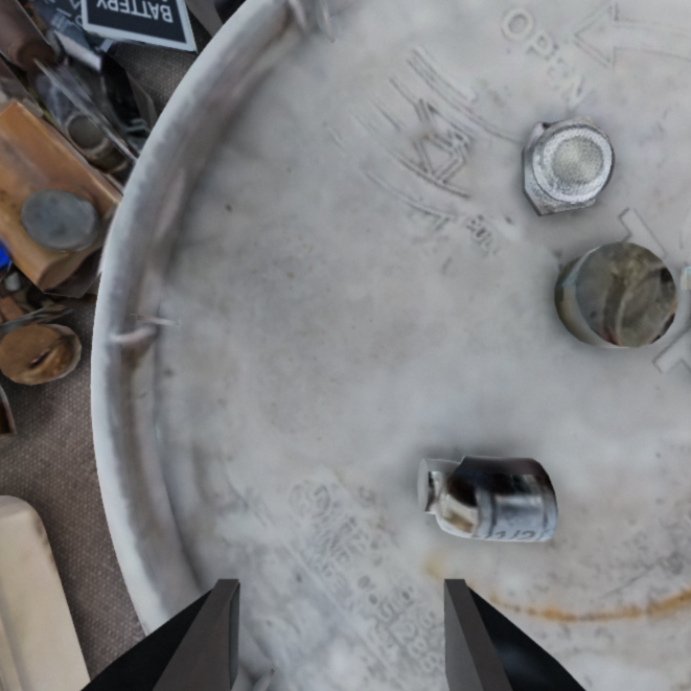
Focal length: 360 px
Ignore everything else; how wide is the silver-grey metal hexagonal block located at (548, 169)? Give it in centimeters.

3.9 cm

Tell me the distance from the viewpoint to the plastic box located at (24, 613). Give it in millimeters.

143 mm

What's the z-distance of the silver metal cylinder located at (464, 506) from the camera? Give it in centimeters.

12.9 cm

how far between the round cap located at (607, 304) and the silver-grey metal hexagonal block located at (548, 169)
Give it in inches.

2.4 in

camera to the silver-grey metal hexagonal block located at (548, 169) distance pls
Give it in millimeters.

153 mm

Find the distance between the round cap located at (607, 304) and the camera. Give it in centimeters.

14.4 cm

